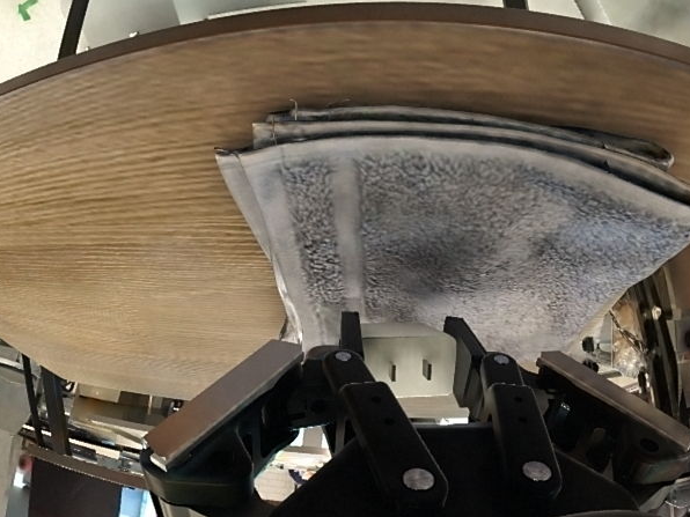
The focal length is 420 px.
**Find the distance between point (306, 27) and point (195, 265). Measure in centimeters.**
They're about 15.3cm apart.

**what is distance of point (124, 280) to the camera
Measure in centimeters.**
Roughly 24.7cm from the viewpoint.

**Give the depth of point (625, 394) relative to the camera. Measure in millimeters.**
I'd say 97mm.

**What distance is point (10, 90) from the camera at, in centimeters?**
12.5cm.

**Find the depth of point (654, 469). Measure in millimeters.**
Depth: 73mm.

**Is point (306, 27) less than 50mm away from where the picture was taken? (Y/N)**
N

